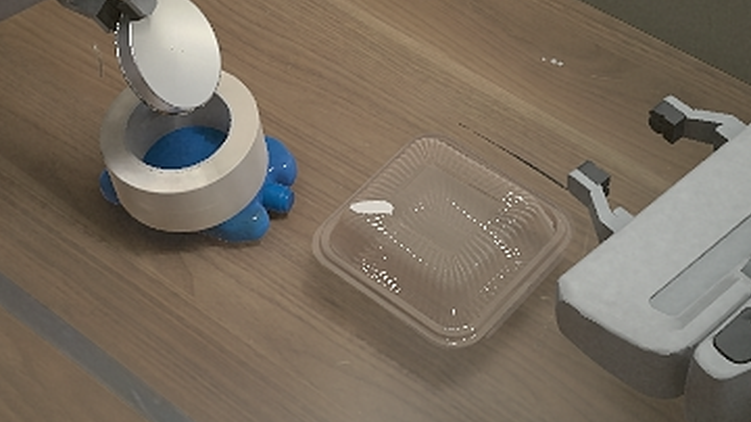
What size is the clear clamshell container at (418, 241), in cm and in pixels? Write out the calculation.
True size ≈ 13.2 cm
Opposite edges: (363, 183), (528, 296)
Apparent size = √((528 − 363)² + (296 − 183)²) = 200 px
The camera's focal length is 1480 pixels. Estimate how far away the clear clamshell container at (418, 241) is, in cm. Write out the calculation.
Depth = focal length × true size ÷ apparent size = 1480 × 13.2 ÷ 200 = 97.7 cm
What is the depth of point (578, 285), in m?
0.734
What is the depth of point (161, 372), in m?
1.023
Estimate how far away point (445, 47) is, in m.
1.164
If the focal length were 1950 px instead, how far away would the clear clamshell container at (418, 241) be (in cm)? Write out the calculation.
Depth = focal length × true size ÷ apparent size = 1950 × 13.2 ÷ 200 = 128.7 cm
